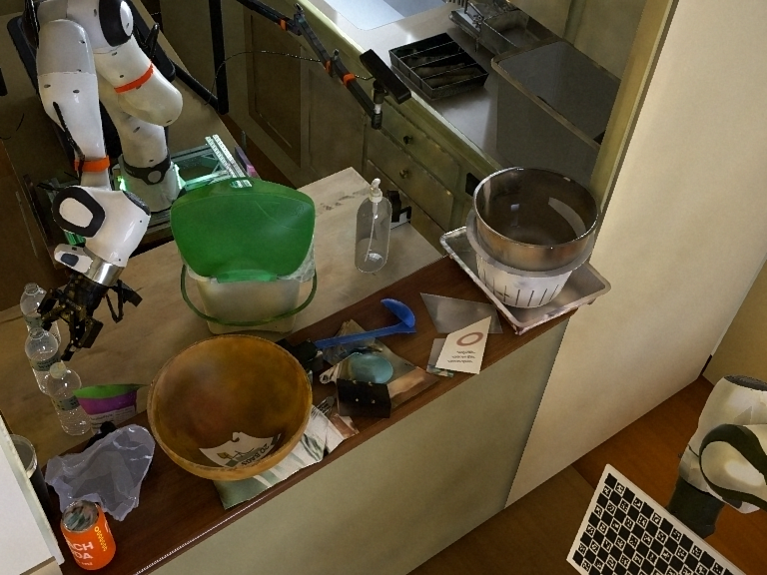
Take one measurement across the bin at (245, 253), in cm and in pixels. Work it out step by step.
Physical size: about 24.3 cm
Endpoints: (183, 257), (307, 254)
Size in pixels = sqrt((307 - 183)^2 + (257 - 254)^2) = 124 px
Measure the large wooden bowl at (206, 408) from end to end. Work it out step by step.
Physical size: about 28.4 cm
Endpoints: (173, 462), (285, 350)
Size in pixels = sqrt((285 - 173)^2 + (462 - 350)^2) = 158 px
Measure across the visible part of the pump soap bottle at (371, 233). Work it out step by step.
Physical size: about 8.2 cm
Endpoints: (355, 233), (389, 235)
Size in pixels = sqrt((389 - 355)^2 + (235 - 233)^2) = 34 px
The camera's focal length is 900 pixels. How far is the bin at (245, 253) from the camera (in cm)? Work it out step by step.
Depth = focal length * physical size / size in pixels = 900 * 24.3 / 124 = 176.4 cm
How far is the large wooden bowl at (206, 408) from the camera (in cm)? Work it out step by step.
Depth = focal length * physical size / size in pixels = 900 * 28.4 / 158 = 161.8 cm
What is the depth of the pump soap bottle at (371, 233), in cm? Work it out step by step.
Depth = focal length * physical size / size in pixels = 900 * 8.2 / 34 = 217.1 cm
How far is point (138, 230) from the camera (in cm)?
175.0
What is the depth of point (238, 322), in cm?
193.5
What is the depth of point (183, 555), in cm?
169.4
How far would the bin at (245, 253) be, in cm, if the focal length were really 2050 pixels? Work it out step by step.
Depth = focal length * physical size / size in pixels = 2050 * 24.3 / 124 = 401.7 cm
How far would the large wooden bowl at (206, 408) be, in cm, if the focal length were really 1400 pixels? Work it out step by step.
Depth = focal length * physical size / size in pixels = 1400 * 28.4 / 158 = 251.6 cm
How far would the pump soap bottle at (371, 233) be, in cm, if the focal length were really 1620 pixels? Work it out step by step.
Depth = focal length * physical size / size in pixels = 1620 * 8.2 / 34 = 390.7 cm
